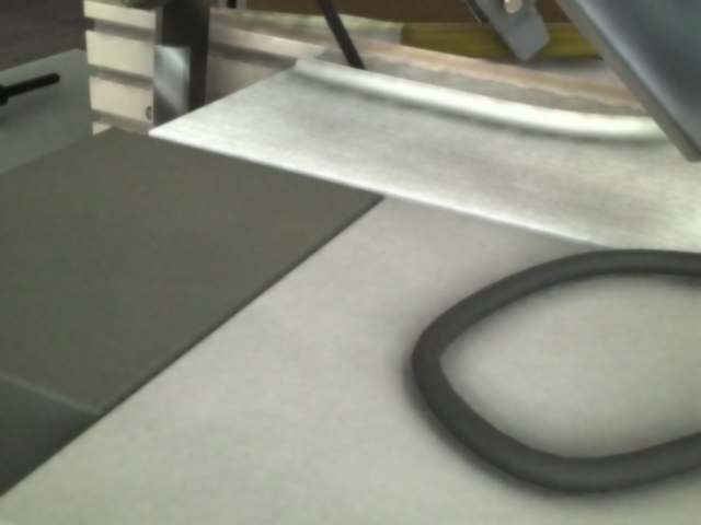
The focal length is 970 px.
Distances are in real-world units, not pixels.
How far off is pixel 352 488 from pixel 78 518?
43 mm

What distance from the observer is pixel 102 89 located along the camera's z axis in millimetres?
464

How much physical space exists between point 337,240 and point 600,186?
3.41 inches

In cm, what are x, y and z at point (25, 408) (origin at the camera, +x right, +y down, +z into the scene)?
(-6.1, 2.8, 18.3)

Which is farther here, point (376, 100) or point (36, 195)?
point (376, 100)

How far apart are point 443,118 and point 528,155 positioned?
3.9cm

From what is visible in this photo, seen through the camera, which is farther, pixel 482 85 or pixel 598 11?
pixel 482 85

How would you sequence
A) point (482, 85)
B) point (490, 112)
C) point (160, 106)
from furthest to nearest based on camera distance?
1. point (160, 106)
2. point (482, 85)
3. point (490, 112)

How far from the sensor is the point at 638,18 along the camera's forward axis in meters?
0.227

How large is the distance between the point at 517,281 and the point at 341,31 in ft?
0.579

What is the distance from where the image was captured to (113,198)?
0.256 metres

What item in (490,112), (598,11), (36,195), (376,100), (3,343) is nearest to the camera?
(3,343)

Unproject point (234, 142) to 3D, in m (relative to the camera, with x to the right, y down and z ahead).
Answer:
(-0.035, -0.036, 0.296)

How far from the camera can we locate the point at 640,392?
190 millimetres

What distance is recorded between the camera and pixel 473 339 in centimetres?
20.4

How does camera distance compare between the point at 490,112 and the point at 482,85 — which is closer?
the point at 490,112

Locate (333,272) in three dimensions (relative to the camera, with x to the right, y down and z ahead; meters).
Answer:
(-0.004, 0.002, 0.226)

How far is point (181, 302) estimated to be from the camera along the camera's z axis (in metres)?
0.210

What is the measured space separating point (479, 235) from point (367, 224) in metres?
0.029

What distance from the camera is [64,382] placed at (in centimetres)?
18.1

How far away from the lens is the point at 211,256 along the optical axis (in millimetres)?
230

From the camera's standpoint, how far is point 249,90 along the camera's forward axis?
0.343m

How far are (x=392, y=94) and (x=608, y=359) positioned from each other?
0.531ft
